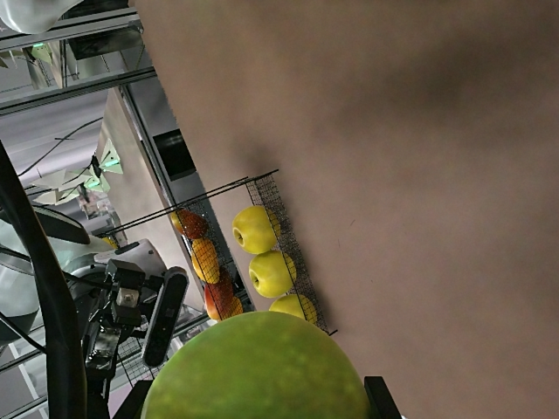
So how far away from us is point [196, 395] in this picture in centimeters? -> The distance between the camera and point [196, 395] comes out to 13.6 cm.
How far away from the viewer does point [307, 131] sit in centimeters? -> The depth of point [307, 131] is 84.1 cm.
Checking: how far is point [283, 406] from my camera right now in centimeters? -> Relative to the camera, point [283, 406] sits at a depth of 13.2 cm.
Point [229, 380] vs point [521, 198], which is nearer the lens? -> Of point [229, 380] and point [521, 198], the shallower in depth is point [229, 380].
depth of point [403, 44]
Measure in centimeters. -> Seen from the camera, point [403, 44] lies at a depth of 57.6 cm.
